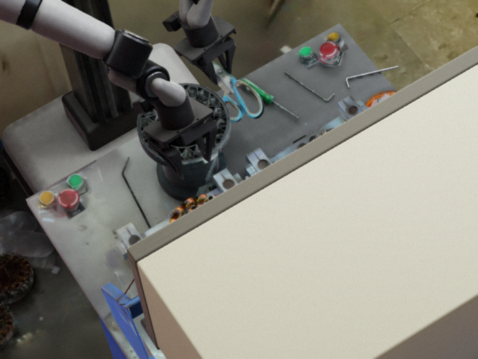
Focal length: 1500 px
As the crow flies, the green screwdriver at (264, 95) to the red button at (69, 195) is 0.4 metres.
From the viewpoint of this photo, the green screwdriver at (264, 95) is 2.8 metres away.
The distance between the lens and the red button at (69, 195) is 2.7 metres.
